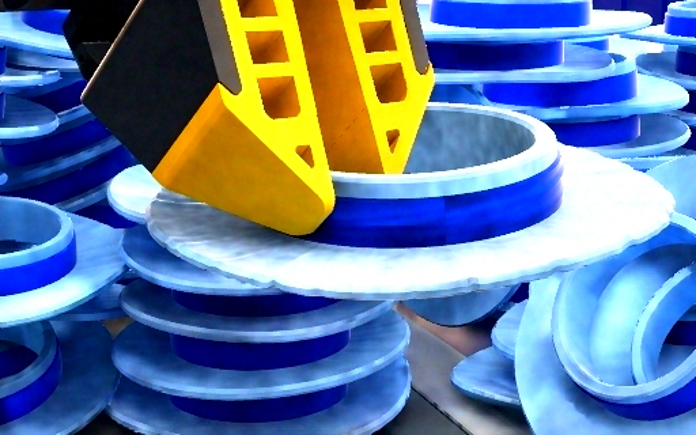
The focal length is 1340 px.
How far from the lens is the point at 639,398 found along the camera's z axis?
473mm

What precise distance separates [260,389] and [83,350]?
0.373 feet

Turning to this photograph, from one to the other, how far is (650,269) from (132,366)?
0.221 metres

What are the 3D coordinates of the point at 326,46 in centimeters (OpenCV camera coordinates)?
(-0.5, -4.1, 32.2)

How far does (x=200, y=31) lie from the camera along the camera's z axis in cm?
29.1

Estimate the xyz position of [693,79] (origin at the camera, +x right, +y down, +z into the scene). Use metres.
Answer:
(0.195, -0.078, 0.753)

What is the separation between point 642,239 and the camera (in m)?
0.307

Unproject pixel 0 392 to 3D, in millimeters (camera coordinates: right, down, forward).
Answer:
(-146, 73, 562)

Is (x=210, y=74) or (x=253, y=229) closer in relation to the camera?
(x=210, y=74)

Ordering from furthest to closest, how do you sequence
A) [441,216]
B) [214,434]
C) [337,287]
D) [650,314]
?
[214,434] → [650,314] → [441,216] → [337,287]

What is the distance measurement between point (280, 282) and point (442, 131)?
0.323 feet

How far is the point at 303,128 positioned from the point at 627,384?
0.857 feet

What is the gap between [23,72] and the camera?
661 mm

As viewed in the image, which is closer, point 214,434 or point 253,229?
point 253,229

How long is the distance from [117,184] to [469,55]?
0.184 metres

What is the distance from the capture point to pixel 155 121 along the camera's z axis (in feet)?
1.014

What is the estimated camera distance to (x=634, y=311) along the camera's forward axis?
53.0 cm

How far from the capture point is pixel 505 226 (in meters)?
0.314

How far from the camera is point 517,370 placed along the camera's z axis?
54.0 cm

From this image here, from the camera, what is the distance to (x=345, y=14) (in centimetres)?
31.7

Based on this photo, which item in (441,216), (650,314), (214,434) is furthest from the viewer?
(214,434)
